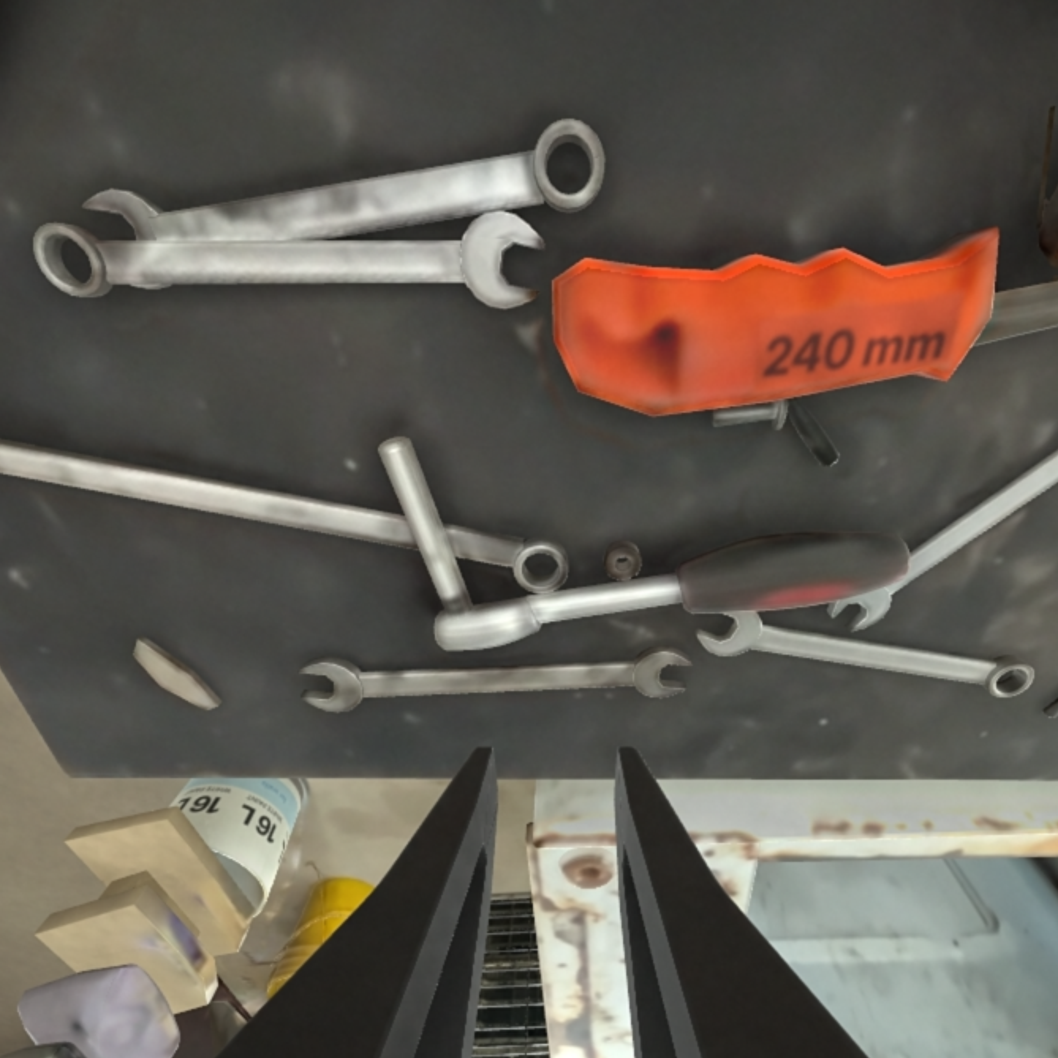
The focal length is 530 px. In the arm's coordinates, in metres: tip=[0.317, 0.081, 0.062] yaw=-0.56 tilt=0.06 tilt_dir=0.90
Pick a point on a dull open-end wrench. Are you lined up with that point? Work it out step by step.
Dull open-end wrench: at (571, 677)
Going straight down, the gripper lands at: (559, 572)
Error right in the image ≈ 0.004 m
Error up in the image ≈ -0.044 m
Image right, in the arm's axes = (cos(yaw), sin(yaw)) = (cos(-0.56), sin(-0.56)) = (0.847, -0.531)
Image up, in the arm's axes = (-sin(yaw), cos(yaw)) = (0.531, 0.847)
Move = error right × image right + error up × image up = 0.004 × (0.847, -0.531) + (-0.044) × (0.531, 0.847) = (-0.020, -0.039) m
Target = tip + move = (0.317, 0.081) + (-0.020, -0.039) = (0.297, 0.042) m
Distance to move = √((-0.020)² + (-0.039)²) = 0.044 m
Lined up (within 0.02 m)? 0.044 ≥ 0.02, so no
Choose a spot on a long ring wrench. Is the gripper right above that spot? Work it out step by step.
Long ring wrench: at (331, 513)
Going straight down, the gripper lands at: (559, 572)
Error right in the image ≈ -0.067 m
Error up in the image ≈ 0.018 m
Image right, in the arm's axes = (cos(yaw), sin(yaw)) = (cos(-0.56), sin(-0.56)) = (0.847, -0.531)
Image up, in the arm's axes = (-sin(yaw), cos(yaw)) = (0.531, 0.847)
Move = error right × image right + error up × image up = -0.067 × (0.847, -0.531) + 0.018 × (0.531, 0.847) = (-0.047, 0.051) m
Target = tip + move = (0.317, 0.081) + (-0.047, 0.051) = (0.270, 0.132) m
Distance to move = √((-0.047)² + 0.051²) = 0.069 m
Lined up (within 0.02 m)? 0.069 ≥ 0.02, so no
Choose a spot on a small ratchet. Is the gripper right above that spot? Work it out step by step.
Small ratchet: at (715, 576)
Going straight down, the gripper lands at: (559, 572)
Error right in the image ≈ 0.045 m
Error up in the image ≈ 0.003 m
Image right, in the arm's axes = (cos(yaw), sin(yaw)) = (cos(-0.56), sin(-0.56)) = (0.847, -0.531)
Image up, in the arm's axes = (-sin(yaw), cos(yaw)) = (0.531, 0.847)
Move = error right × image right + error up × image up = 0.045 × (0.847, -0.531) + 0.003 × (0.531, 0.847) = (0.040, -0.021) m
Target = tip + move = (0.317, 0.081) + (0.040, -0.021) = (0.357, 0.060) m
Distance to move = √(0.040² + (-0.021)²) = 0.045 m
Lined up (within 0.02 m)? 0.045 ≥ 0.02, so no
